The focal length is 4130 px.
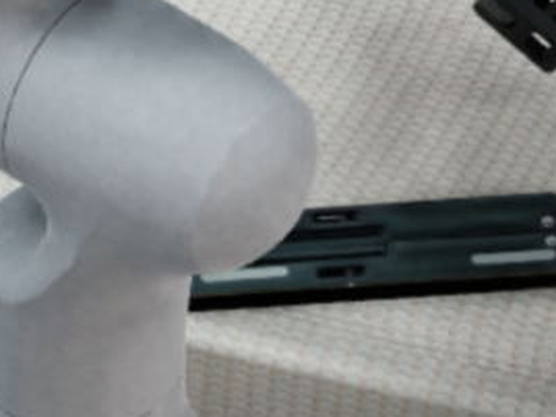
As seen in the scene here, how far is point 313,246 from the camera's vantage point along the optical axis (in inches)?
92.59

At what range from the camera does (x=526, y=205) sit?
237.7 cm

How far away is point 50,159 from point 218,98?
3.45 inches

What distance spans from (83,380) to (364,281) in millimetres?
320

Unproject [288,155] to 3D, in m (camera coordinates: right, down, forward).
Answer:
(0.005, -0.024, 1.911)

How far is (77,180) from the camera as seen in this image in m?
1.925

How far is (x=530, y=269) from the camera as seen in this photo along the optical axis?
7.685ft

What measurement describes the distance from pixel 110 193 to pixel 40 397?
184 millimetres

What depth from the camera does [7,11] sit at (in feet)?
6.319

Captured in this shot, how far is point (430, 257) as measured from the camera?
2.347 m

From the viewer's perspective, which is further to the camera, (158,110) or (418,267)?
(418,267)

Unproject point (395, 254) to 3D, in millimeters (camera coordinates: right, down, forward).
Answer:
(67, 26, 2347)

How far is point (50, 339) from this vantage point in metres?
2.029

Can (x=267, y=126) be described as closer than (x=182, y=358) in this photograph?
Yes

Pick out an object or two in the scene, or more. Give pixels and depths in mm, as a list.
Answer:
- black folded laptop stand (352,250): 2351 mm

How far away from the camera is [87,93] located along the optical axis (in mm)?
1914

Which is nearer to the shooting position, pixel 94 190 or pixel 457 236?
pixel 94 190

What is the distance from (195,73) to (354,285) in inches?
17.43
